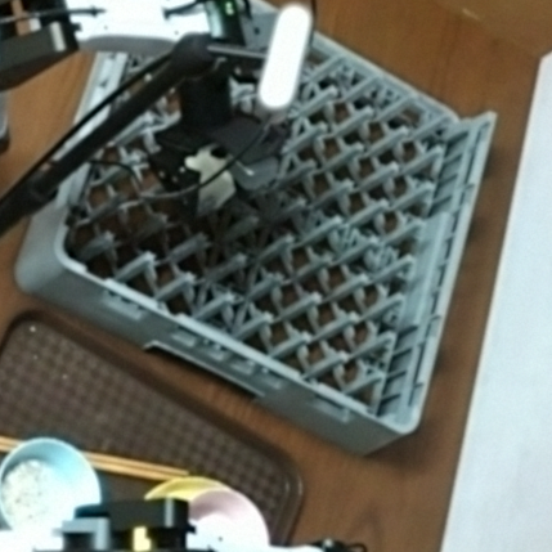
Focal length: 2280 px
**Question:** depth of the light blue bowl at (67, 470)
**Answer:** About 2.52 m

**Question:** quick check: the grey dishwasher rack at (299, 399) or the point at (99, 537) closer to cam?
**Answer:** The point at (99, 537)

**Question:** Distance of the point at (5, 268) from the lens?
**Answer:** About 2.58 m

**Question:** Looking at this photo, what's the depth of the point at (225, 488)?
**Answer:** About 2.60 m

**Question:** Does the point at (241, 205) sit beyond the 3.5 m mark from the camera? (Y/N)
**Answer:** N

